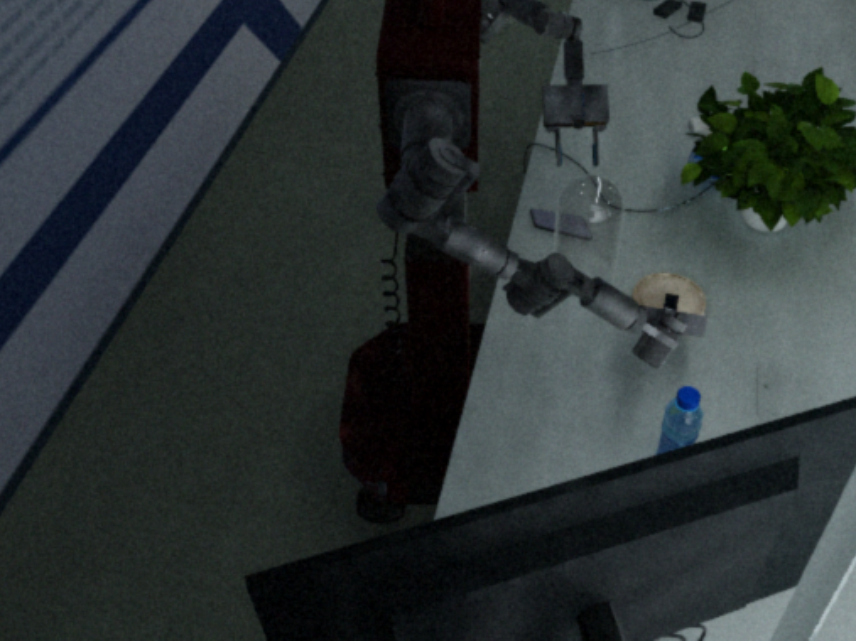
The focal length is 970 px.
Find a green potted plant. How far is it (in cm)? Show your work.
Location: (814, 174)
Edge pixels: (716, 182), (855, 102)
Size in pixels = √((855 − 716)² + (182 − 102)²) = 160 px
Physical size ≈ 37.8 cm
Distance from the camera = focal length × physical size / size in pixels = 970 × 37.8 / 160 = 229.2 cm
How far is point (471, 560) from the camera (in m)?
0.868
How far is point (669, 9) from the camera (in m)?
3.063
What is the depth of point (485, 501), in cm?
176.6
